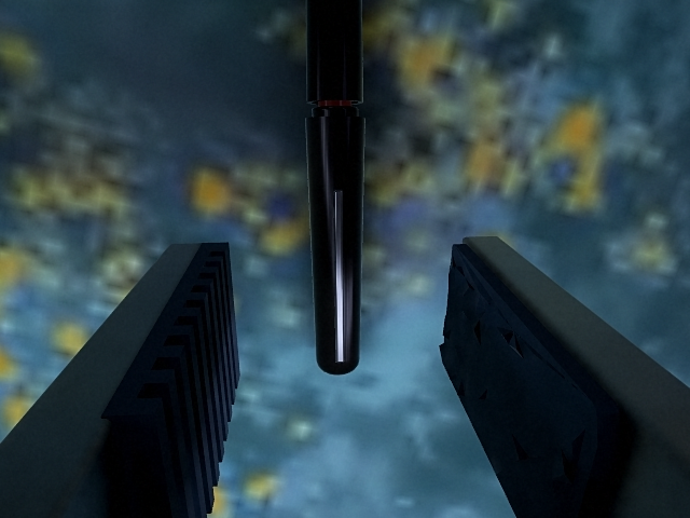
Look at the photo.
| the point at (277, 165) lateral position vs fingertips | left: 0.01 m |
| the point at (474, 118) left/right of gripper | right |
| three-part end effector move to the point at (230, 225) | left: 0.02 m, up: 0.00 m and forward: 0.04 m |
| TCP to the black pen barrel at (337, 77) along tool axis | 0.03 m |
